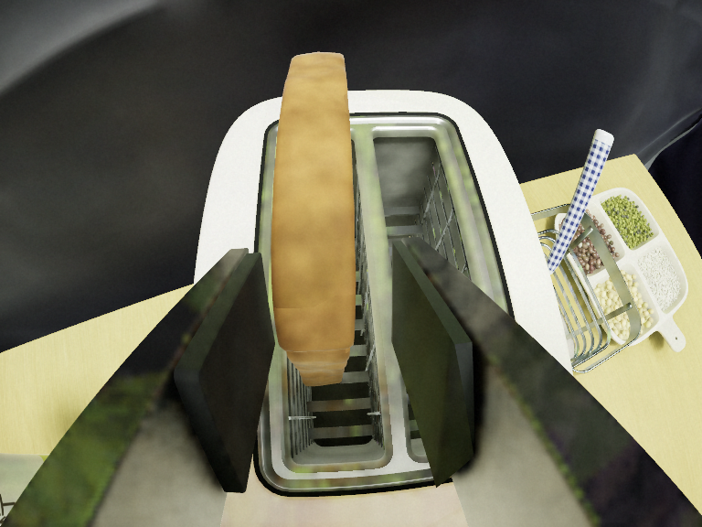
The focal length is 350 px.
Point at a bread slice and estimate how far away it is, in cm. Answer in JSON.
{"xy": [304, 310], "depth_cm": 6.4}
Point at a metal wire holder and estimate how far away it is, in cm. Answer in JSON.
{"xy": [633, 335], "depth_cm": 16.5}
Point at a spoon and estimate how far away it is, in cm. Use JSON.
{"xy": [600, 147], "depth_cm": 16.9}
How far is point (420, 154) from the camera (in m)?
0.166
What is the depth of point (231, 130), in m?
0.143
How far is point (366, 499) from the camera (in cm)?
8.3
